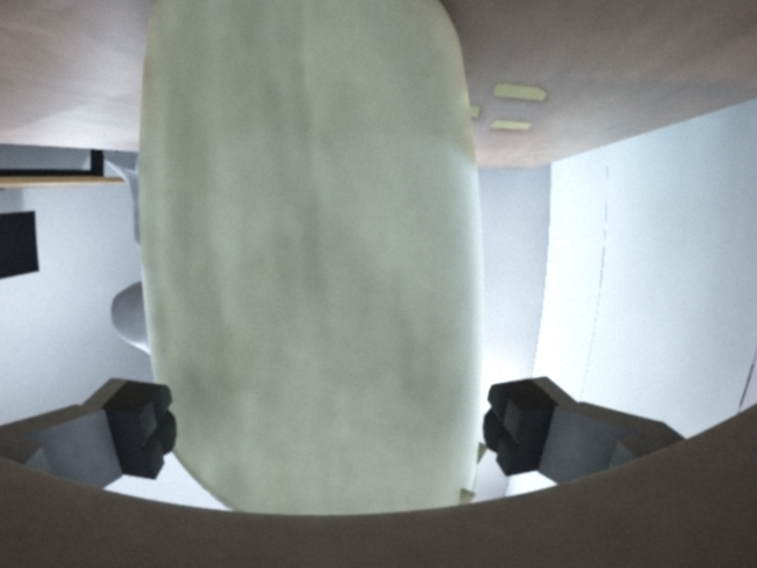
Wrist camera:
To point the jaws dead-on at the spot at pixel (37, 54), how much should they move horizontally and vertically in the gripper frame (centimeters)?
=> left 11.8 cm; up 11.1 cm
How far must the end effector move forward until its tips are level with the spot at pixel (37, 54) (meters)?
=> 0.046 m
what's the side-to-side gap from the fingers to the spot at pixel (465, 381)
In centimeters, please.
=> right 3.8 cm
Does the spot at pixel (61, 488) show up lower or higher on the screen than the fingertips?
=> lower
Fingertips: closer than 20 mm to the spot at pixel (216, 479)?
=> no
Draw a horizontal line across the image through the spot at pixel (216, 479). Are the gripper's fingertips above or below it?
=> above
